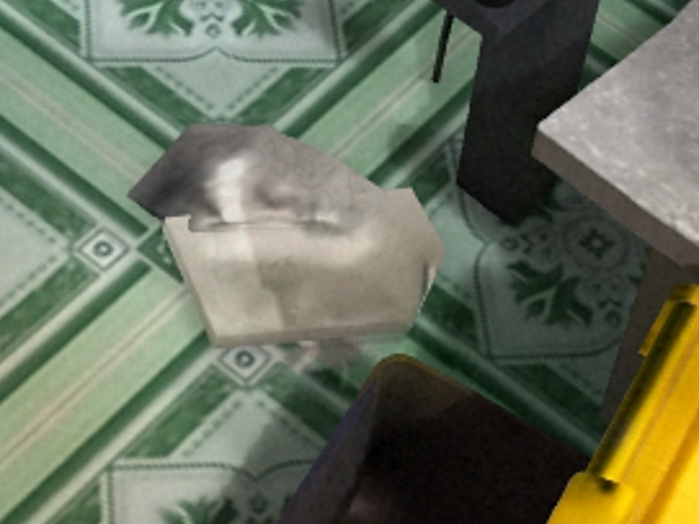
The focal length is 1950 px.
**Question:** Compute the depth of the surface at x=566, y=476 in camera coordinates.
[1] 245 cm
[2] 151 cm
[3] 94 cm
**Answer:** [3] 94 cm

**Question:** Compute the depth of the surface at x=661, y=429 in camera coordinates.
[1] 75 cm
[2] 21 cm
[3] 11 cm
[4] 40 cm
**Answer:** [1] 75 cm

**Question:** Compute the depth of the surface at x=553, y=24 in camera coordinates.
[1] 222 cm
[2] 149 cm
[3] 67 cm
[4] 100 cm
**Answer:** [4] 100 cm

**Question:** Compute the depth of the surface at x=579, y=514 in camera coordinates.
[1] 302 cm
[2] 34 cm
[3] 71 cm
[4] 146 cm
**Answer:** [3] 71 cm

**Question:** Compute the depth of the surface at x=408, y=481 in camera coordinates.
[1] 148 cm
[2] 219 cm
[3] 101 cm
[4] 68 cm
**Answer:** [3] 101 cm

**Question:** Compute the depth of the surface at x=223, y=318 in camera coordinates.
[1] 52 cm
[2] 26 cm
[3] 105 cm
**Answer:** [3] 105 cm

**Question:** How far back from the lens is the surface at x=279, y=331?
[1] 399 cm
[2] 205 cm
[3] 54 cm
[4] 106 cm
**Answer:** [4] 106 cm

